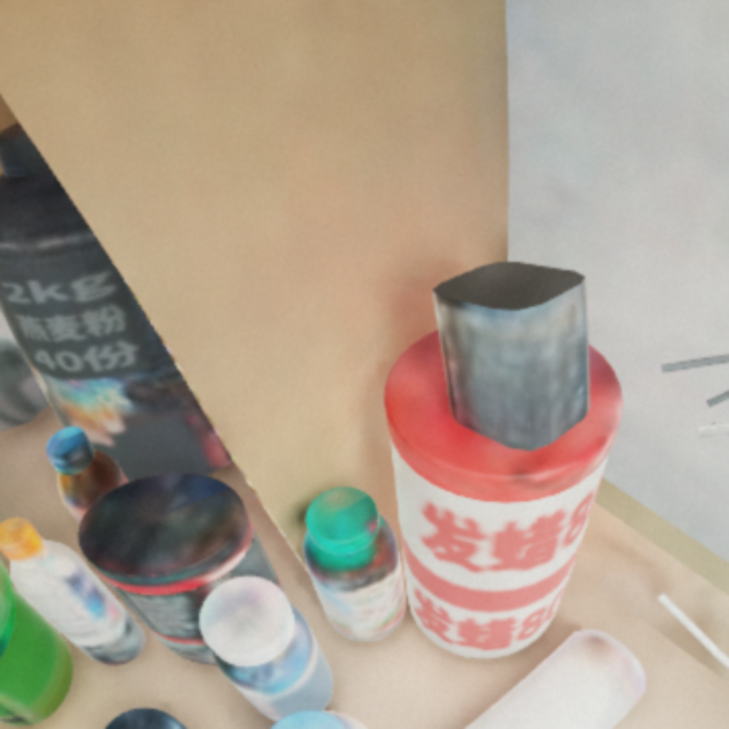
Input: The pill bottle at (x=254, y=636) closer than 30 cm to the lens? (Y/N)
Output: Y
Input: what is distance of the green container at (x=35, y=689) to the camera
Measure in cm. Just the number.
Output: 27
Input: Work out which of pixel (x=466, y=307) and pixel (x=403, y=486) is closer to the camera.
Output: pixel (x=466, y=307)
Input: Tell me the distance from the camera to pixel (x=344, y=579). Measure in cm. Just the number.
Output: 27
Input: I want to know how far pixel (x=490, y=366) is from the camera. Measure in cm. Just the number.
Output: 18
